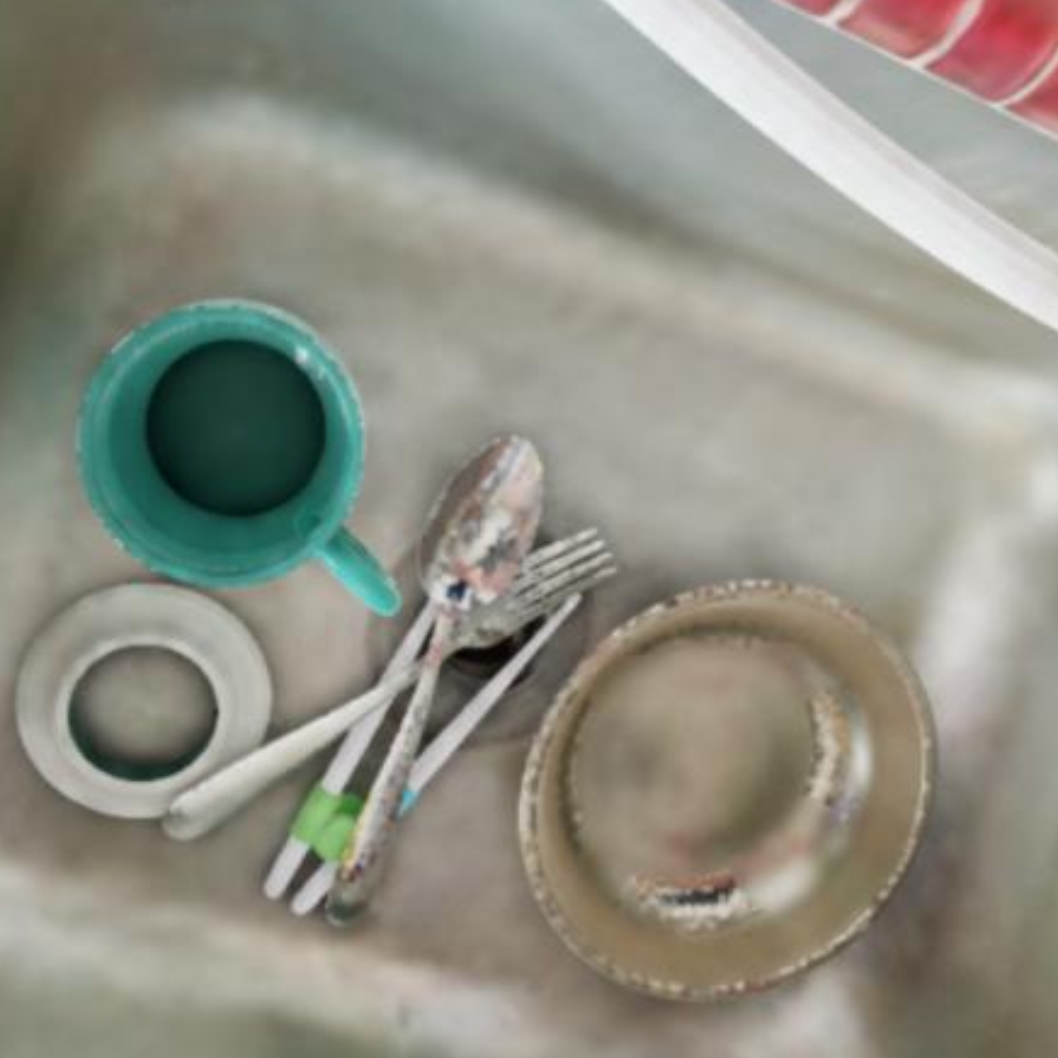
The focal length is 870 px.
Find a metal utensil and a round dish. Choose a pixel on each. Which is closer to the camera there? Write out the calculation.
Metal utensil: pixel (270, 763), depth ≈ 31.4 cm
Round dish: pixel (804, 721), depth ≈ 35.3 cm
Compare the depths: 31.4 < 35.3
Closer: metal utensil
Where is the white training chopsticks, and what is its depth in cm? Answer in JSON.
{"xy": [311, 826], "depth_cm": 31.8}
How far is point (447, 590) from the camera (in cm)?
31.2
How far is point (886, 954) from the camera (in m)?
0.35
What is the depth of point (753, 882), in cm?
35.7
